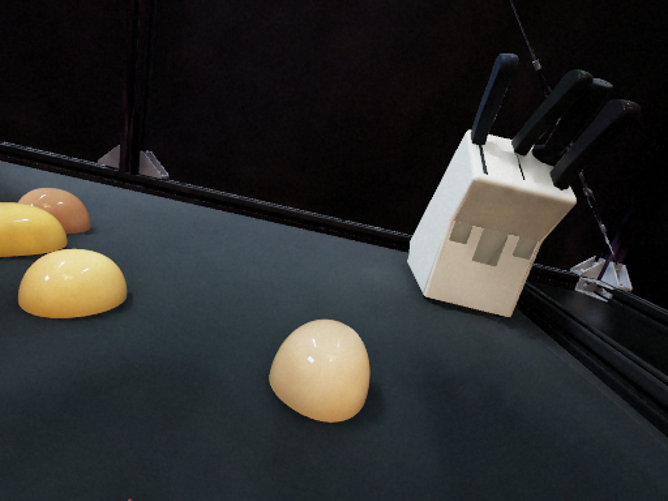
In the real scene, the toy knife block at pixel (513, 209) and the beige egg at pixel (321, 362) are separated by 17.8 centimetres, point to point.
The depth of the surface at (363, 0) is 35.6 centimetres.
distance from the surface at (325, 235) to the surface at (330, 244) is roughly 3.6 centimetres
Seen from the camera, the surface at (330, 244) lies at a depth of 36.3 centimetres.
